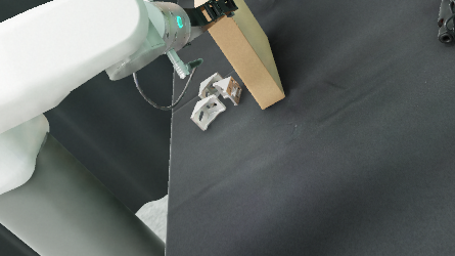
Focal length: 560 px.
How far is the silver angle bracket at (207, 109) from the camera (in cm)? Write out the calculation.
Actual size ≈ 5.5 cm
Endpoints: (195, 122), (217, 99)
Size in pixels = √((217 − 195)² + (122 − 99)²) = 32 px
Depth = focal length × actual size / size in pixels = 560 × 5.5 / 32 = 96.2 cm
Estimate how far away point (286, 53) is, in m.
0.967
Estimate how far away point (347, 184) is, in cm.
66.1
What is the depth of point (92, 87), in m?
2.046
